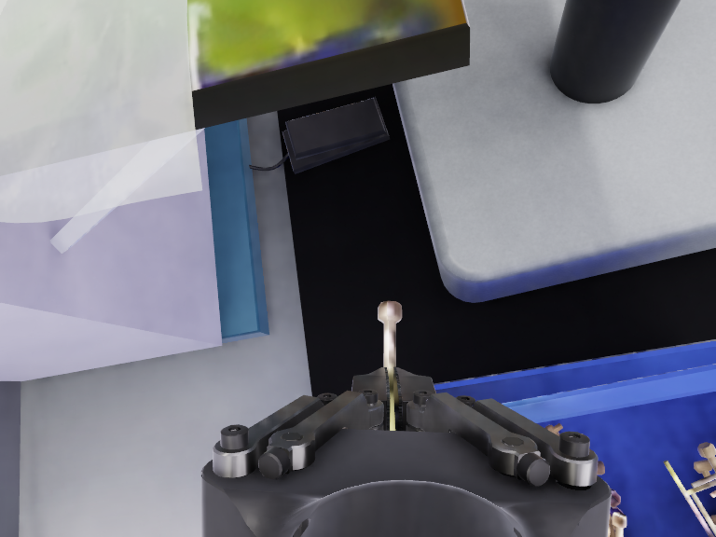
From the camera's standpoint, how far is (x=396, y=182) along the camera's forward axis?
1.10 m

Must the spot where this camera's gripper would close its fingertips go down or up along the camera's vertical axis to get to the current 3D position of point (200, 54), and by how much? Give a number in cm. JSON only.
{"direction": "up", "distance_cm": 14.9}

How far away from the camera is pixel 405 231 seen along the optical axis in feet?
3.53

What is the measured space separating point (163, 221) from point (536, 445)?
875 mm

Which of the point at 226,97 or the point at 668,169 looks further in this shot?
the point at 668,169

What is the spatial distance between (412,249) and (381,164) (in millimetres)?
198

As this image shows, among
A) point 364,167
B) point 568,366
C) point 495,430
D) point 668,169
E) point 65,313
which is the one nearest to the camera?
point 495,430

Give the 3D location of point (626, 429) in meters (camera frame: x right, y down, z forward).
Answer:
(0.242, 0.145, 0.478)

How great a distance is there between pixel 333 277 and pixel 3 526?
2.716ft

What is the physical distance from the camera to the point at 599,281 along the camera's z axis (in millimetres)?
982

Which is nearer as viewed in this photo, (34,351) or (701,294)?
(34,351)

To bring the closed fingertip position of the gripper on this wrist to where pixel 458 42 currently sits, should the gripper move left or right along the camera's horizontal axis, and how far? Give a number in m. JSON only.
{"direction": "right", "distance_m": 0.031}

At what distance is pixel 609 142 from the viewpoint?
30.62 inches

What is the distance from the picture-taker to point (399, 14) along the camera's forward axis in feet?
0.78

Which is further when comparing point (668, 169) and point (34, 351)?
point (34, 351)

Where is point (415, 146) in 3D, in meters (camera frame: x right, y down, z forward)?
(0.091, -0.192, 0.839)

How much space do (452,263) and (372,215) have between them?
1.141 feet

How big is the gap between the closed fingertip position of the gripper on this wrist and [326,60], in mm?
144

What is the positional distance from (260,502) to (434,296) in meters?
0.94

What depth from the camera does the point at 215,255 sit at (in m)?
1.08

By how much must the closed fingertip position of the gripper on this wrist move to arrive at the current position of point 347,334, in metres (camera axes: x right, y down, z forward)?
(-0.035, 0.084, 0.814)

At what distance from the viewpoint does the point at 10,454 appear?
1113 mm

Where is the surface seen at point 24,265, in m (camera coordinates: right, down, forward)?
(-0.367, -0.004, 0.584)

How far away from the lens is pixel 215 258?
1.08m

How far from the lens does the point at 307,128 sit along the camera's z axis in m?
1.11

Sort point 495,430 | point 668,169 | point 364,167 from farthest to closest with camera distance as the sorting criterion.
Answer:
point 364,167
point 668,169
point 495,430

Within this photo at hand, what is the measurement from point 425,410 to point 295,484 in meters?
0.06
